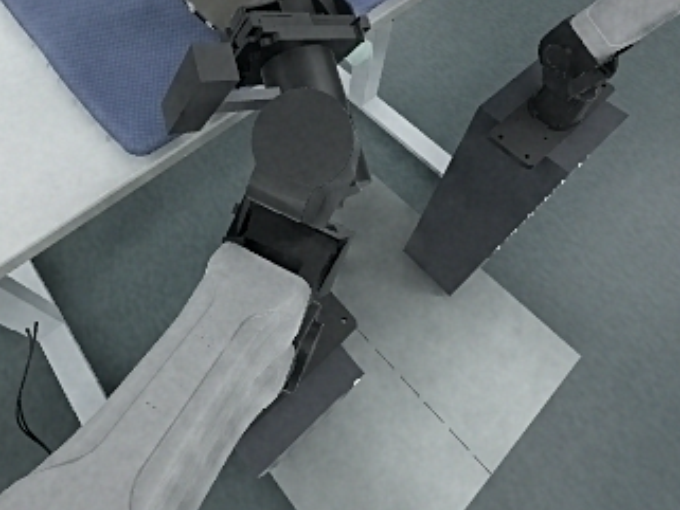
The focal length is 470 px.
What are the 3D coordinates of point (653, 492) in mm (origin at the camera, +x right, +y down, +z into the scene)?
(579, 414, 1158)

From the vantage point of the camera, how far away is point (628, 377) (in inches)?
48.27

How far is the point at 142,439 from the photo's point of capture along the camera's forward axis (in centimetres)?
21.4

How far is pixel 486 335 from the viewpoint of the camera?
3.713 feet

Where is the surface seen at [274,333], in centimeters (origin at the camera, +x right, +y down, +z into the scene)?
(-4.3, 3.6, 28.1)

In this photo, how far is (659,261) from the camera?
4.363ft

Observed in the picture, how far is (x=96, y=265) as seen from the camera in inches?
45.89

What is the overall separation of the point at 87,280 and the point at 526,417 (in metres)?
1.02

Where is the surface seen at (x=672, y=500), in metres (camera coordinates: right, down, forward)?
(0.611, 0.426, 1.157)

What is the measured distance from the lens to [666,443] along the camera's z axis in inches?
46.87

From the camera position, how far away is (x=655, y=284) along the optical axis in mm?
1308

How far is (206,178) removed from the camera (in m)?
1.28

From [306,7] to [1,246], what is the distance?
355 mm

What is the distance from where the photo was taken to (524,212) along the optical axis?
2.458ft
